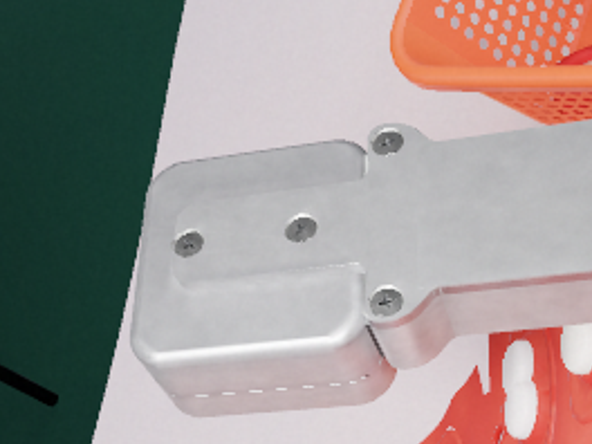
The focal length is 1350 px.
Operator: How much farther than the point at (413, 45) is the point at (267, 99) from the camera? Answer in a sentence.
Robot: Along the optical axis, the point at (267, 99) is offset behind the point at (413, 45) by 17.3 centimetres.
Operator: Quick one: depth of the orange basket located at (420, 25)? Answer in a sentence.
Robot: The orange basket located at (420, 25) sits 57.1 centimetres from the camera.
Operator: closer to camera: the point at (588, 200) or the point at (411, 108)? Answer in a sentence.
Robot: Of the two, the point at (588, 200) and the point at (411, 108), the one nearest the camera is the point at (588, 200).
